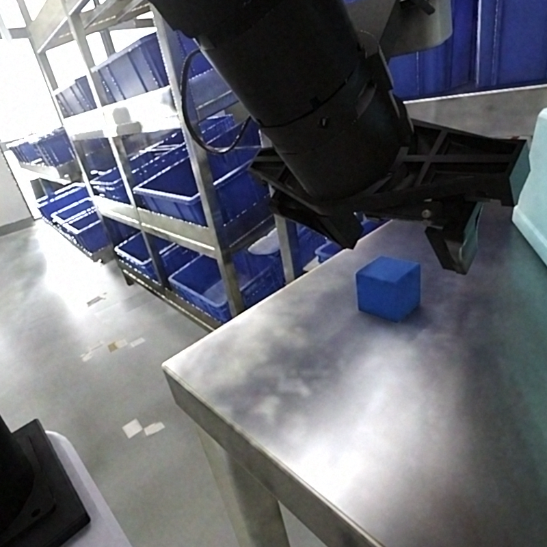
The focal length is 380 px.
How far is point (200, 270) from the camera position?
5.806ft

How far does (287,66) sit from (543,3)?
1.880ft

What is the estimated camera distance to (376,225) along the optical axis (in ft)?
3.818

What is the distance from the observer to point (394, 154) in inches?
7.37

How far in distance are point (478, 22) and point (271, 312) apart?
21.97 inches

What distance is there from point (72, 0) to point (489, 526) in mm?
1700

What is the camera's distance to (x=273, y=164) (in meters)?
0.252

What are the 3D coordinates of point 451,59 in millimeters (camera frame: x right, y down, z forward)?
(290, -350, 631)

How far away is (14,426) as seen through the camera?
139.9 cm

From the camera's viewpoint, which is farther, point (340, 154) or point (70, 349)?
point (70, 349)

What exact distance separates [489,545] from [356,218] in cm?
20.3

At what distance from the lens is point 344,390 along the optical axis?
0.226 meters

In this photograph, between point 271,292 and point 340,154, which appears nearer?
point 340,154

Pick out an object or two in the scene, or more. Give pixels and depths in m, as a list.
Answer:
- blue cube (392, 294): 0.264 m

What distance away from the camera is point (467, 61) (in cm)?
69.1

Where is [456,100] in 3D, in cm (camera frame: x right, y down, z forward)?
(26.5, -25.2, 56.0)

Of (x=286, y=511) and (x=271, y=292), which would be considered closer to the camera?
(x=286, y=511)

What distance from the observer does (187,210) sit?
49.47 inches
